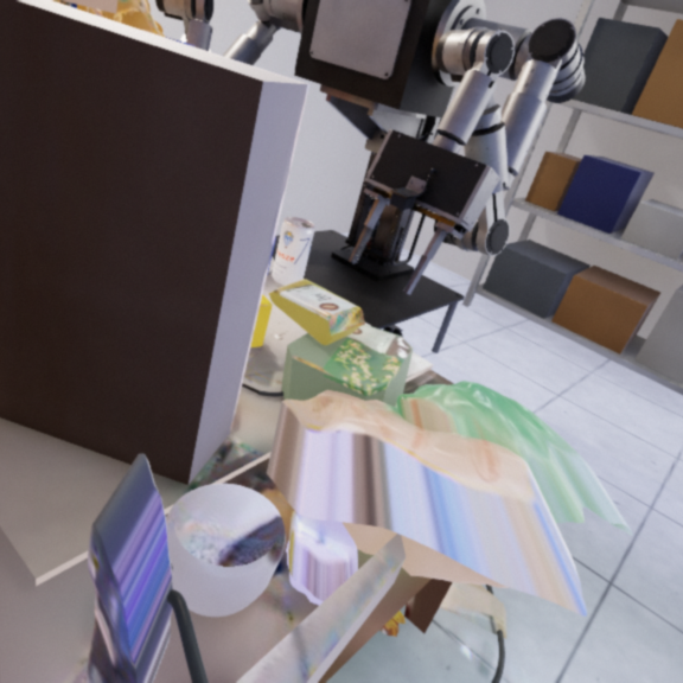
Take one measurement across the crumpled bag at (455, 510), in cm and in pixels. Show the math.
Physical size ≈ 28.4 cm
Edges: (272, 443), (569, 552)
Size in the image = √((569 - 272)² + (552 - 443)²) = 316 px
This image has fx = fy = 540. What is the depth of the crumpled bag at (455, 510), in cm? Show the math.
Distance = focal length · physical size / size in the image = 540 · 28.4 / 316 = 48.5 cm
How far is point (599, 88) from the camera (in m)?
2.071
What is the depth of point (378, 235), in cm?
146.2
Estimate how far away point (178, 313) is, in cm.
42.9
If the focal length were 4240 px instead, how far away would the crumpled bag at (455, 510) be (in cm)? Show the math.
Distance = focal length · physical size / size in the image = 4240 · 28.4 / 316 = 381.1 cm
